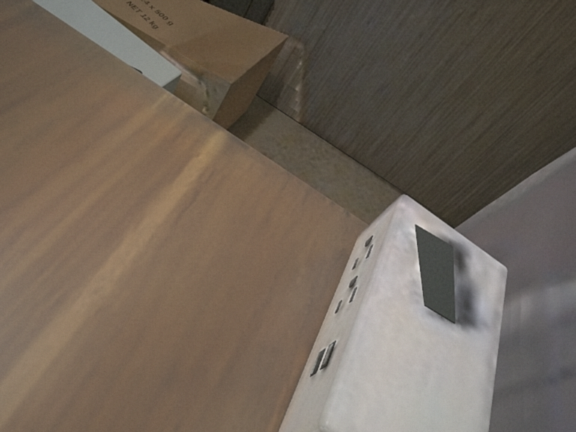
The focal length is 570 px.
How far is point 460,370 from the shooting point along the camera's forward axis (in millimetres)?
245

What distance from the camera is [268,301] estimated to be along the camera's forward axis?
278 millimetres

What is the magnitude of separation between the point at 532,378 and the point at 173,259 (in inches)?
7.39

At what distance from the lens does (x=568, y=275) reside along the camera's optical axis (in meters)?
0.31

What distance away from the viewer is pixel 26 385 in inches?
8.21

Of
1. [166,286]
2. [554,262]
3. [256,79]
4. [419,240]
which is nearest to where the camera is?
[166,286]

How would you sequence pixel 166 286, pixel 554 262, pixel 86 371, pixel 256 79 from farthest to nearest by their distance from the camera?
pixel 256 79 → pixel 554 262 → pixel 166 286 → pixel 86 371

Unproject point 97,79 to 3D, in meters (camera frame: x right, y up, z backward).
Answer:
(-0.103, 0.073, -0.309)

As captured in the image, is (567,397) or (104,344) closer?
(104,344)

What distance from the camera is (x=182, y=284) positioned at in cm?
26.2

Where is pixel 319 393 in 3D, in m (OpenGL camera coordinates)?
(0.012, -0.068, -0.221)

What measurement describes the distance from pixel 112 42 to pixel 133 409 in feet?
3.50

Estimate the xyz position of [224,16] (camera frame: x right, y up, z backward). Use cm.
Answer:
(-15.7, 49.4, -141.9)

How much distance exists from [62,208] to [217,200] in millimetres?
77

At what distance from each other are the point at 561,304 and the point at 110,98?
26.1cm

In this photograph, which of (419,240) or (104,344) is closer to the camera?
(104,344)

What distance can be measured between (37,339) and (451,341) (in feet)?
0.56

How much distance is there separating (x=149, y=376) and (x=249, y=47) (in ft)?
4.11

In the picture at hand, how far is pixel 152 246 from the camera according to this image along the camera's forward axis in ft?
0.87

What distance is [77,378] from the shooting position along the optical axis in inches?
8.58

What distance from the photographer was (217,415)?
0.23 metres

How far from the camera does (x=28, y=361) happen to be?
213 mm

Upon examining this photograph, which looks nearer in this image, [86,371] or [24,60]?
[86,371]
